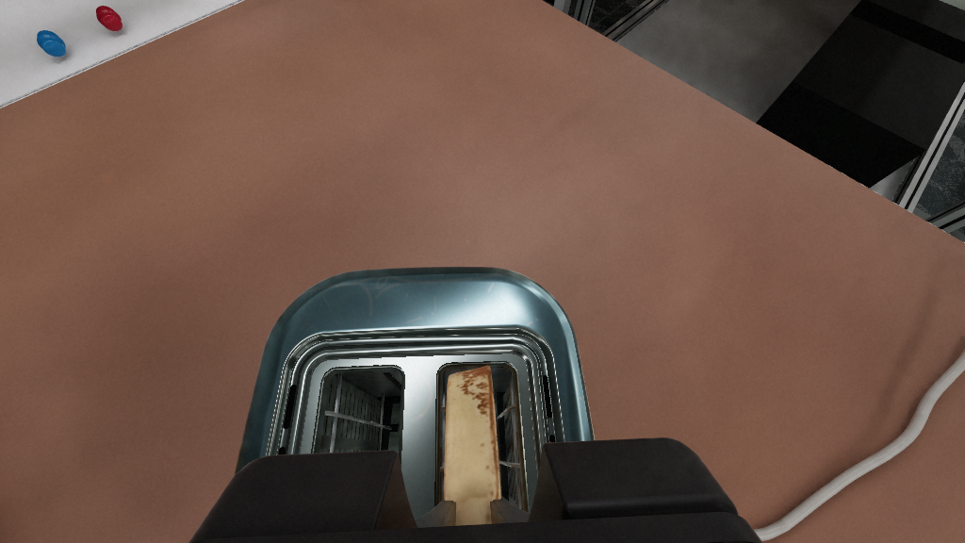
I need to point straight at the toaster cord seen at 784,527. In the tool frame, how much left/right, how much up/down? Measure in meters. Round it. The gripper should go 0.25m to the right and 0.16m down.
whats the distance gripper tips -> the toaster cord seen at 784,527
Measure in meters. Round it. I estimate 0.31m.
